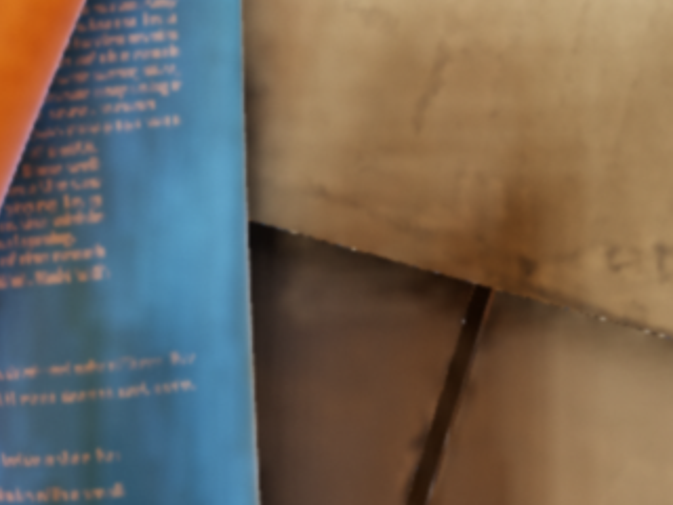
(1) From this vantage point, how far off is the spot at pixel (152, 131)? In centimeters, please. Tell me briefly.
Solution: The range from the camera to the spot at pixel (152, 131) is 13.2 centimeters.
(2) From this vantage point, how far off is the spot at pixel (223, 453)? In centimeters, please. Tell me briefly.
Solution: The range from the camera to the spot at pixel (223, 453) is 13.2 centimeters.
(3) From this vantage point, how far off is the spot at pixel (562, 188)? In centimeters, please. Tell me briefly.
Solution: The range from the camera to the spot at pixel (562, 188) is 14.5 centimeters.
